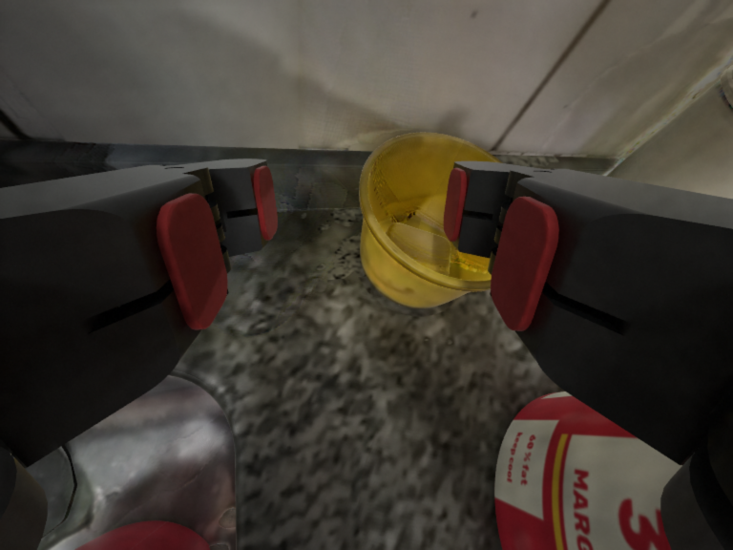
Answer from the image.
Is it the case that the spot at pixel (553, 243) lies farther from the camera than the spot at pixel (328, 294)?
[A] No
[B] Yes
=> A
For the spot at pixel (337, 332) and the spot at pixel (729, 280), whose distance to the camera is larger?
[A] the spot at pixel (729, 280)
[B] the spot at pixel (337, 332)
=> B
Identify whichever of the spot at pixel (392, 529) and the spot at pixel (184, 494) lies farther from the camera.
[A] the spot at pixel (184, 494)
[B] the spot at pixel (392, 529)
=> A
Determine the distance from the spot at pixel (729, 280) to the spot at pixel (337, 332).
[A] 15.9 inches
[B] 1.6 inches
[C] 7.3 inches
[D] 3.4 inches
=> C
